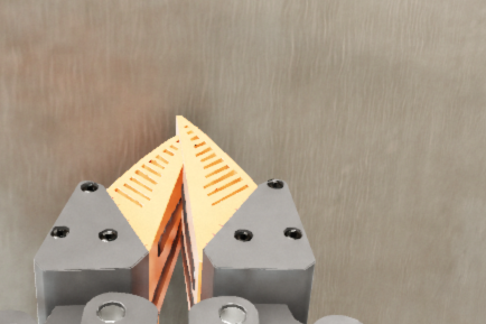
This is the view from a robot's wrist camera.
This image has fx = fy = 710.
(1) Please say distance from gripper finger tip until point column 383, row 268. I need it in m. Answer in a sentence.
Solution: The distance from the fingertips to point column 383, row 268 is 0.120 metres.
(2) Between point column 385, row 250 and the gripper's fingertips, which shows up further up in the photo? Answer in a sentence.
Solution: The gripper's fingertips are further up in the photo.
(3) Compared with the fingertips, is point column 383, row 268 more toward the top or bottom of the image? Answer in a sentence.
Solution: Point column 383, row 268 is closer to the bottom edge than the fingertips.
